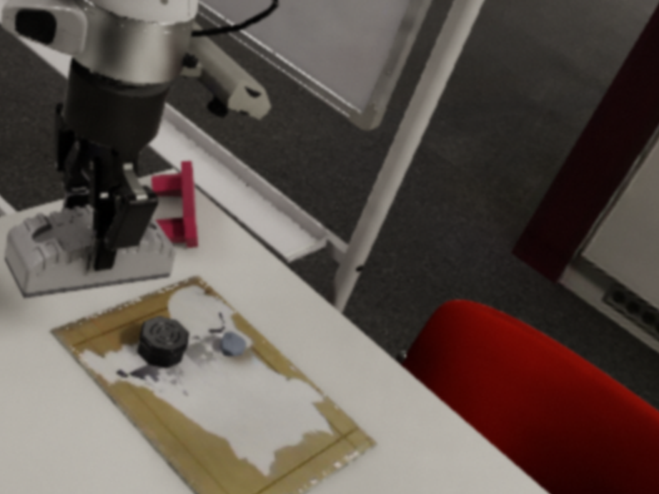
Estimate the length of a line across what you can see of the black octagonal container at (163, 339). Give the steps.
Real size: about 5.4 cm
Edge pixels: (158, 365), (168, 317)
Size in pixels = sqrt((168 - 158)^2 + (365 - 317)^2) = 49 px
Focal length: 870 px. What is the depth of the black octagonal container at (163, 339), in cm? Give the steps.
Depth = focal length * real size / size in pixels = 870 * 5.4 / 49 = 95.9 cm
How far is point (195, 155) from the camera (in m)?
1.36
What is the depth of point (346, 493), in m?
0.85
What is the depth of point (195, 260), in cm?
106.4
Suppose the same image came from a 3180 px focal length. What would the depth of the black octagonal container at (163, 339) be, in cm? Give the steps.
Depth = focal length * real size / size in pixels = 3180 * 5.4 / 49 = 350.4 cm
